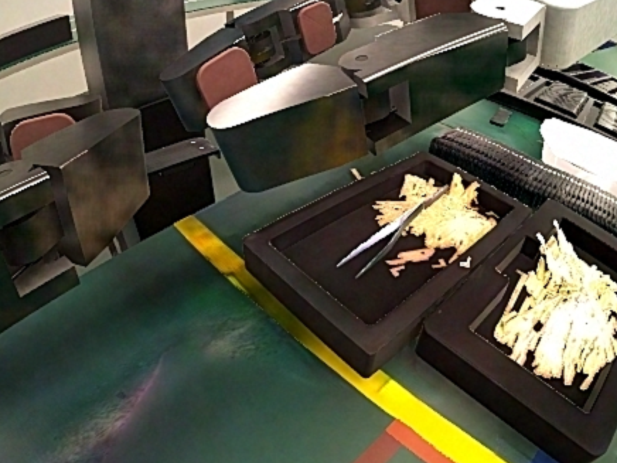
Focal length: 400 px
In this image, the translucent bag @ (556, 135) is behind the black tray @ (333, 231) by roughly 12.2 cm.
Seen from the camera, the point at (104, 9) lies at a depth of 37.9 cm.
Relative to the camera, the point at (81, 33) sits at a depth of 43.9 cm.
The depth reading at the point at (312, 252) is 28.8 cm.
